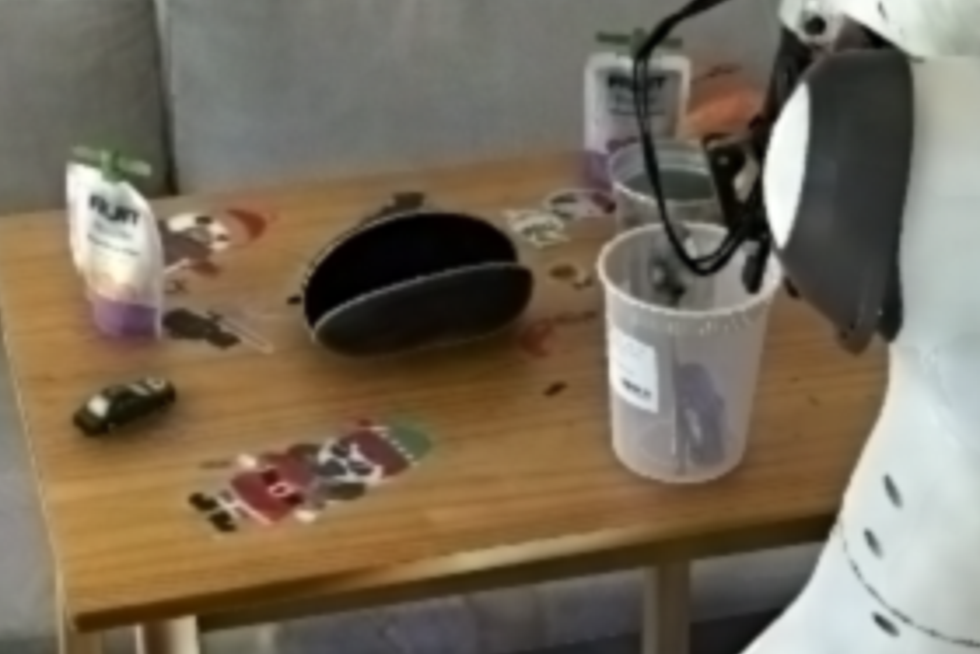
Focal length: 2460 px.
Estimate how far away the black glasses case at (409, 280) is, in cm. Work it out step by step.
Physical size ≈ 16.9 cm
Endpoints: (289, 304), (517, 260)
Size in pixels = √((517 − 289)² + (304 − 260)²) = 232 px
Depth = focal length × physical size / size in pixels = 2460 × 16.9 / 232 = 179.2 cm
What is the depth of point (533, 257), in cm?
184.2
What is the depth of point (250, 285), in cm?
179.3
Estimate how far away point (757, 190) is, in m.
1.366
